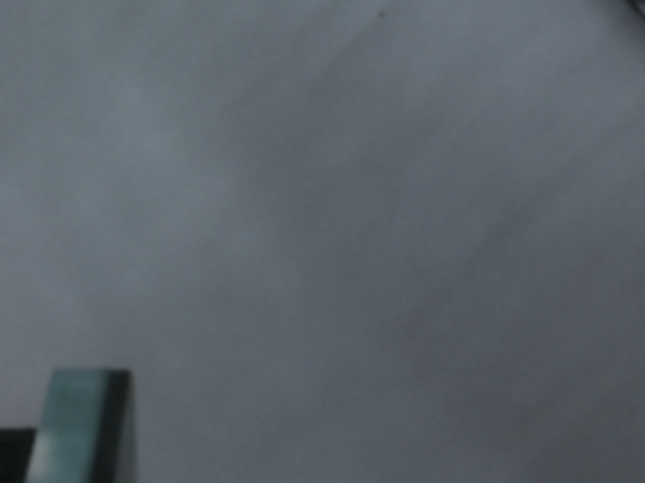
distance from camera to the point at (155,190) (cm) = 55.5
the point at (236,36) / the point at (155,190) distance (cm) = 5.9
camera-to-point at (468,406) distance (cm) = 59.6
estimated depth of the point at (236,36) (cm) = 52.5
range offset the point at (546,136) behind the point at (74,411) (cm) = 40.3
sensor-to-point at (479,174) distance (cm) = 54.8
